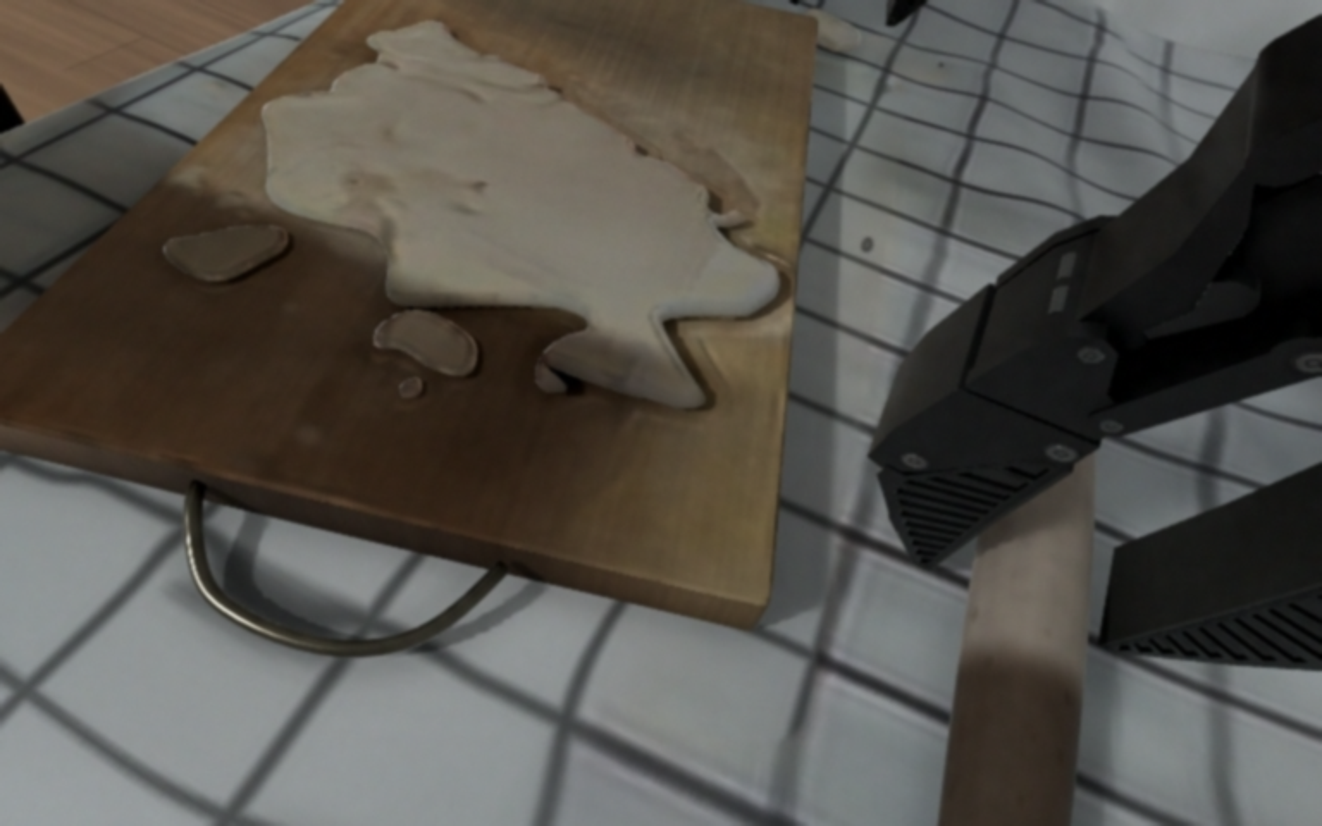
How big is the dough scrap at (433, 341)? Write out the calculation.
True size ≈ 2.7 cm
Edges: (384, 321), (476, 358)
Size in the image = √((476 - 384)² + (358 - 321)²) = 99 px
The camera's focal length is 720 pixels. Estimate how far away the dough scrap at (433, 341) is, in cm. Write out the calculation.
Depth = focal length × true size / size in the image = 720 × 2.7 / 99 = 19.6 cm
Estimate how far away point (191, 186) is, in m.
0.21
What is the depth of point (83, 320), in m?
0.18
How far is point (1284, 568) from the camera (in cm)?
12.9
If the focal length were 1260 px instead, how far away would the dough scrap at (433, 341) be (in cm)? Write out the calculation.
Depth = focal length × true size / size in the image = 1260 × 2.7 / 99 = 34.4 cm
